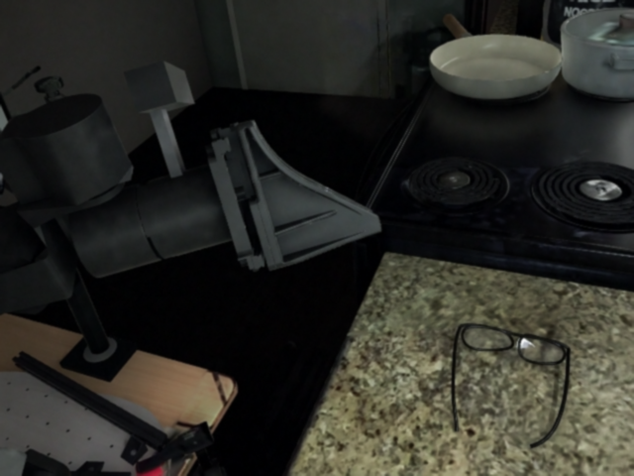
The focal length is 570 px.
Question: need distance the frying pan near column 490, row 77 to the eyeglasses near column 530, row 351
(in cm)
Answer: It's about 76.7 centimeters.

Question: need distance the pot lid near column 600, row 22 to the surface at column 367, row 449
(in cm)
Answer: It's about 103.9 centimeters.

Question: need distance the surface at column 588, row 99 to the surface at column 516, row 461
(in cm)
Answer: It's about 86.4 centimeters.

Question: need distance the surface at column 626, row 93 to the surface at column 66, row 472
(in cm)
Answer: It's about 117.4 centimeters.

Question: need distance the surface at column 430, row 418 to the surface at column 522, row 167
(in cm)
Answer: It's about 53.2 centimeters.

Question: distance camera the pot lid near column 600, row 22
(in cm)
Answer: 120.9 centimeters or so.

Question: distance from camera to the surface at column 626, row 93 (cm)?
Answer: The camera is 115.1 centimeters from the surface at column 626, row 93.

